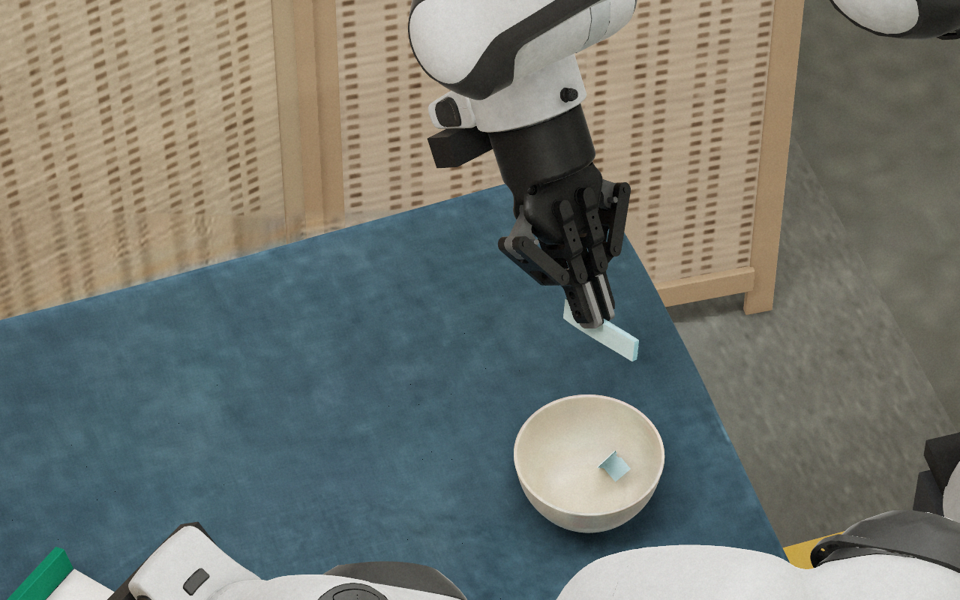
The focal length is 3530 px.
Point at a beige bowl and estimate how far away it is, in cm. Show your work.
Pixel: (559, 447)
Edge pixels: (520, 428), (652, 494)
Apparent size = √((652 − 520)² + (494 − 428)²) = 148 px
True size ≈ 12.0 cm
Distance = focal length × true size / apparent size = 3530 × 12.0 / 148 = 286.2 cm
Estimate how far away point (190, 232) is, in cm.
344.1
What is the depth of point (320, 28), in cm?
332.4
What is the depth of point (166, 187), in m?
3.37
